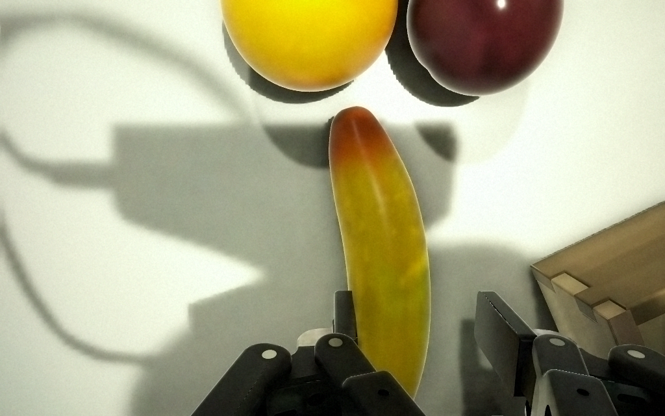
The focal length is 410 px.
Along the tool axis, the spot at pixel column 542, row 270 sits beyond the tool tip by 1.7cm.
Getting the fingertips onto the spot at pixel column 38, row 233 requires moving 16.6cm to the left, 2.6cm up and 2.4cm forward.
In the gripper's forward direction, the gap from the tips to the spot at pixel column 62, row 355 measures 2.3cm.
The left/right displacement of the spot at pixel column 62, row 355 relative to the tool tip is 16.3cm to the left.
Measured sideways from the fingers, the position of the spot at pixel column 542, row 270 is 6.1cm to the right.
